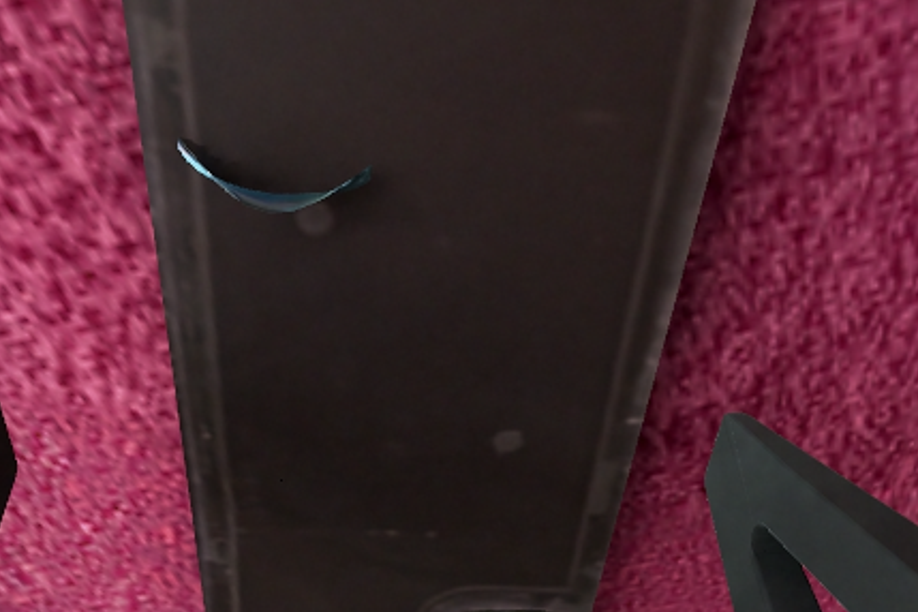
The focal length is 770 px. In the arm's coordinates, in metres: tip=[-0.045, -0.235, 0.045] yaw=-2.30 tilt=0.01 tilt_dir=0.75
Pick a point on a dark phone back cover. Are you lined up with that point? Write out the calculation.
Dark phone back cover: pixel (572, 103)
Where the gripper would land: (373, 381)
Offset right in the picture ≈ 0.025 m
Offset up in the picture ≈ 0.047 m
Picture right, in the arm's axes = (cos(yaw), sin(yaw)) = (cos(-2.30), sin(-2.30)) = (-0.666, -0.746)
Picture up, in the arm's axes = (-sin(yaw), cos(yaw)) = (0.746, -0.666)
Move = offset right * picture right + offset up * picture up = 0.025 * (-0.666, -0.746) + 0.047 * (0.746, -0.666) = (0.018, -0.050) m
New position = tip + move = (-0.045, -0.235) + (0.018, -0.050) = (-0.027, -0.285) m
Length of the move = sqrt(0.018^2 + (-0.050)^2) = 0.053 m
Lined up (within 0.02 m)? 0.053 >= 0.02, so no
